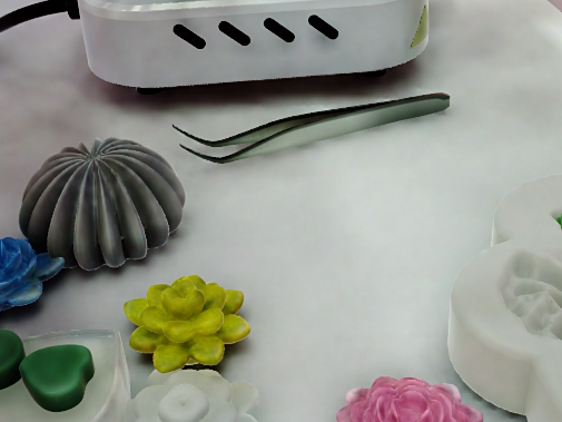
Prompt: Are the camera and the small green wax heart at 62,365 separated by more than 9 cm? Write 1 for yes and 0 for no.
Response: 1

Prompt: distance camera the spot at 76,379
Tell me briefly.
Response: Estimated at 19.5 cm.

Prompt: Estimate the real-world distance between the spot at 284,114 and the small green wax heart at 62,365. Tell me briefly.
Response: Close to 17.8 cm.

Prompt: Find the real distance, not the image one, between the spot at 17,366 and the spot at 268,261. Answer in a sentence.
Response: My estimate is 9.0 cm.

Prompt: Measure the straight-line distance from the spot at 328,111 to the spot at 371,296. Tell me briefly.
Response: Close to 10.4 cm.

